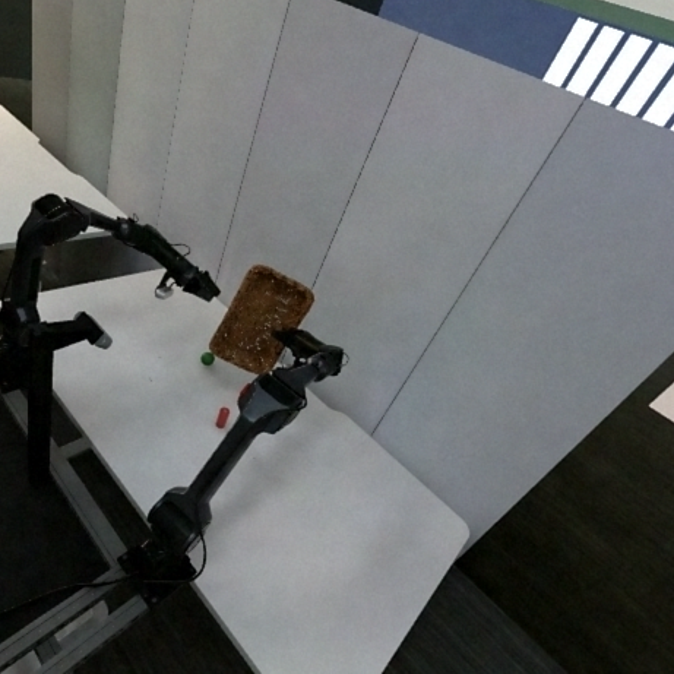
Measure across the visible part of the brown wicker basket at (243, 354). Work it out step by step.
True size ≈ 29.2 cm
Edges: (237, 366), (286, 276)
Size in the image = √((286 − 237)² + (366 − 276)²) = 102 px
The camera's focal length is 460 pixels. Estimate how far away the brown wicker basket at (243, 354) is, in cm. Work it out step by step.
Depth = focal length × true size ÷ size in the image = 460 × 29.2 ÷ 102 = 131.7 cm
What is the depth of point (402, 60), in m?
1.103
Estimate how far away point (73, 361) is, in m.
1.315
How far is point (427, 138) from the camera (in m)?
1.109
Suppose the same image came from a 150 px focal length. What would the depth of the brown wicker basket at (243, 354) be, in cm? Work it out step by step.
Depth = focal length × true size ÷ size in the image = 150 × 29.2 ÷ 102 = 42.9 cm
